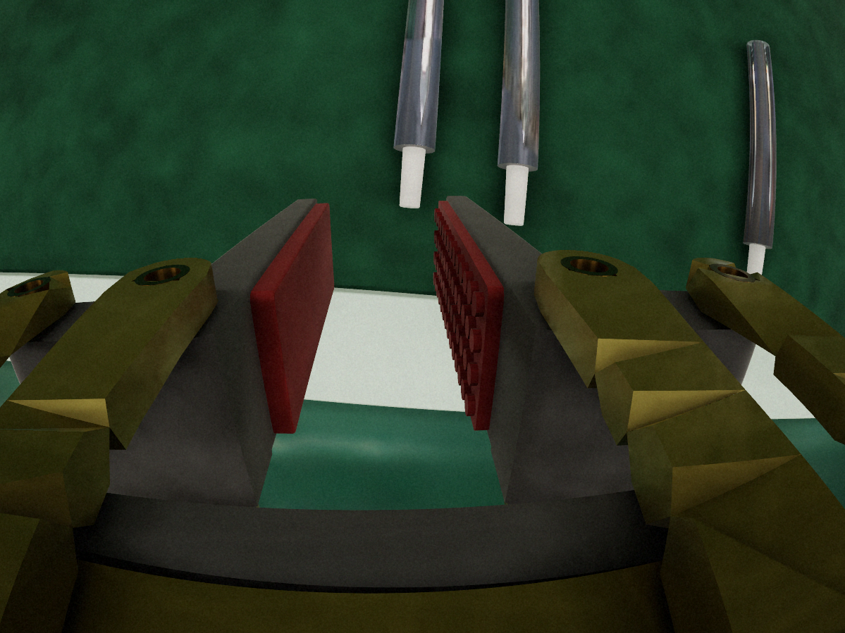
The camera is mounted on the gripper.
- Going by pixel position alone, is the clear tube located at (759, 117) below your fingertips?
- Nope.
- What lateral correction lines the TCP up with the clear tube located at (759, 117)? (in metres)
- Should be 0.182 m to the right.
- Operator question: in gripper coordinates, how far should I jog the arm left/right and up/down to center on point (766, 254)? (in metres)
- The gripper should go 0.197 m to the right and 0.015 m down.
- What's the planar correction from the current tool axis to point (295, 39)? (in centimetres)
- To center point (295, 39) on the tool axis, the gripper moves 3.7 cm to the left and 6.6 cm up.
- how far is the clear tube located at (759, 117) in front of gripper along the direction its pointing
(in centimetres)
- Roughly 8.4 cm.
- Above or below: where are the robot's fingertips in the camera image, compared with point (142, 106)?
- The robot's fingertips appear below point (142, 106) in the camera image.
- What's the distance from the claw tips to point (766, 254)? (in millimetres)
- Approximately 211 mm.
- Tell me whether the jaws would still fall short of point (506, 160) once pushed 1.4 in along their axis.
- yep
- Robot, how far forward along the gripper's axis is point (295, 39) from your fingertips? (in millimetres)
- About 101 mm, forward only.
